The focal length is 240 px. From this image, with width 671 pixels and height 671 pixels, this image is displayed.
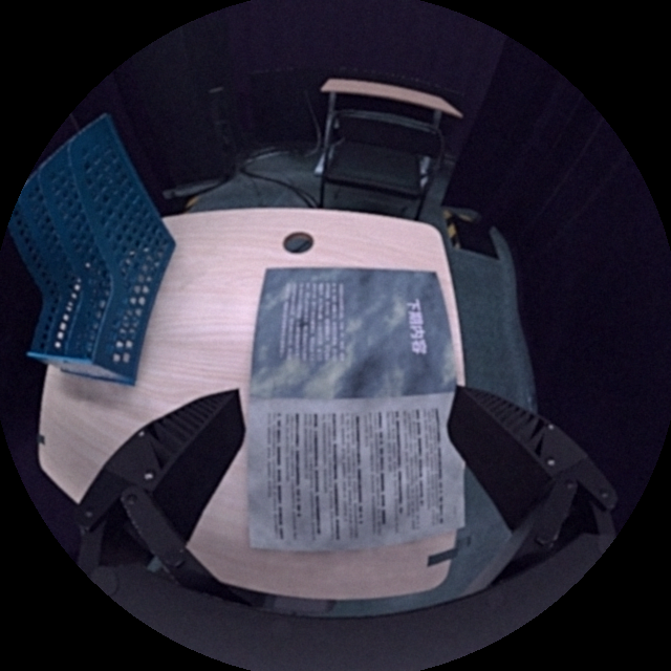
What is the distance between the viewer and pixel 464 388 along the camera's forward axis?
0.302 feet

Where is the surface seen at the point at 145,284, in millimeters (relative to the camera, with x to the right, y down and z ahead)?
(-288, -77, 275)

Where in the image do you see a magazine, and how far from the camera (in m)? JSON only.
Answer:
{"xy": [384, 412], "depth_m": 0.261}

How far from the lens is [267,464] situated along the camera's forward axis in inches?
9.09

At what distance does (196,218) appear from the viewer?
373 mm

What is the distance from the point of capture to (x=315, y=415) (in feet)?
0.840

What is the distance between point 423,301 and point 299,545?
34.7 centimetres

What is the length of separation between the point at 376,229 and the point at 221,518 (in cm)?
48.4

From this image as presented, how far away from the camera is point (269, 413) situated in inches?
9.99

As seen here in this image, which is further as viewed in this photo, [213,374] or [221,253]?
[221,253]

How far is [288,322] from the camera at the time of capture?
29.4 centimetres

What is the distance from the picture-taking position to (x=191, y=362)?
10.84 inches

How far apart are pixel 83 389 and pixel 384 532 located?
0.512 metres

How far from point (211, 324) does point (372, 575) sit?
39.7cm

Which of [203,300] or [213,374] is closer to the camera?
[213,374]

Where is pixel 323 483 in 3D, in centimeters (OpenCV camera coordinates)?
(-1.3, 16.3, 22.7)

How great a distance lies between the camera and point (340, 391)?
0.267 meters
